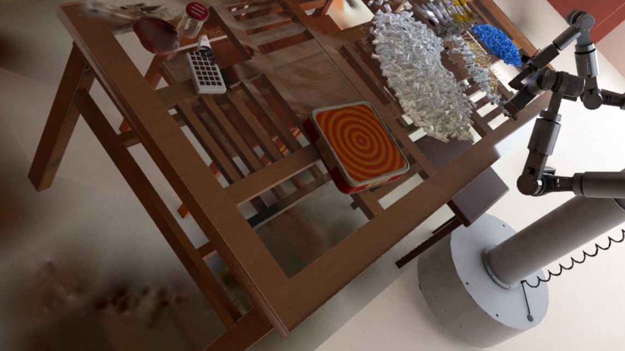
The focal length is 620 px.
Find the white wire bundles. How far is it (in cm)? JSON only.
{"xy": [435, 22], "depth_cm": 229.0}
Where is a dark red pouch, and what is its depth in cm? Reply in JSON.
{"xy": [148, 31], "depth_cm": 150.8}
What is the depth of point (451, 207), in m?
2.320
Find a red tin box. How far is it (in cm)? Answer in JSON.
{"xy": [345, 190], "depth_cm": 157.1}
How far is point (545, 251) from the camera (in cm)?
226.6
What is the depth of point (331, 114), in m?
1.657
